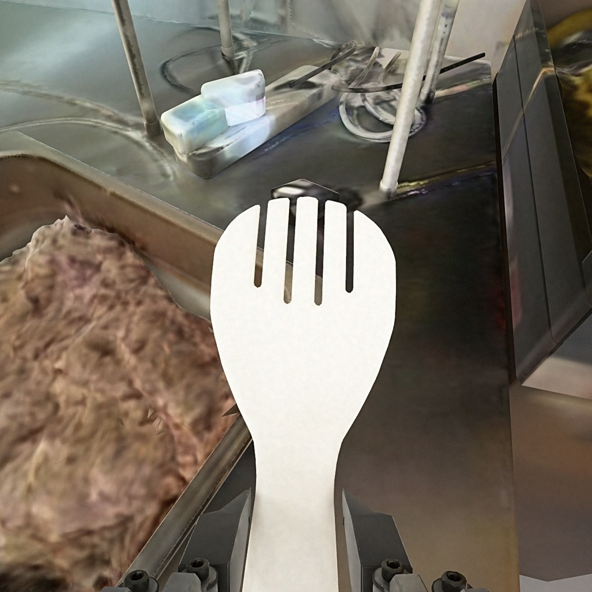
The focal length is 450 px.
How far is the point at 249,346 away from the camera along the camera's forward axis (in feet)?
0.671

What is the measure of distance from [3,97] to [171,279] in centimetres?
41.0

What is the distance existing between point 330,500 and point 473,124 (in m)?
0.528

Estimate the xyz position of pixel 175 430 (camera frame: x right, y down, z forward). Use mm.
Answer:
(-80, 89, 302)

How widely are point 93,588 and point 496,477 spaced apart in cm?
26.5

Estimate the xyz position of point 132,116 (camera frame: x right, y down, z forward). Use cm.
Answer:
(-20.1, -22.0, 55.8)

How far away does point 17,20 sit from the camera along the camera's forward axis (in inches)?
27.74

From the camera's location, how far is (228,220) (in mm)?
455

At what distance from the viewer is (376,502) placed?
302mm

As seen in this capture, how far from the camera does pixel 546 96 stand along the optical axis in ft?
1.346

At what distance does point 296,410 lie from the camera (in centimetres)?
18.9

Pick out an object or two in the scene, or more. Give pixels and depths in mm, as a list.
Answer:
- white slotted spatula (269,342): 207 mm
- off-white rack (399,138): 418 mm
- brownish food (44,394): 302 mm
- pale rectangular block (219,142): 484 mm

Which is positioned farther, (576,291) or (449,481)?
(449,481)

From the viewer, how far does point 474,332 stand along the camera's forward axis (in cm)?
38.2

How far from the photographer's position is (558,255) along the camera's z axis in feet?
1.056

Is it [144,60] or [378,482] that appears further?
[144,60]

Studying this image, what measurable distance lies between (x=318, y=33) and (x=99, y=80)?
12.76 inches

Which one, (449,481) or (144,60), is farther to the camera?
(144,60)
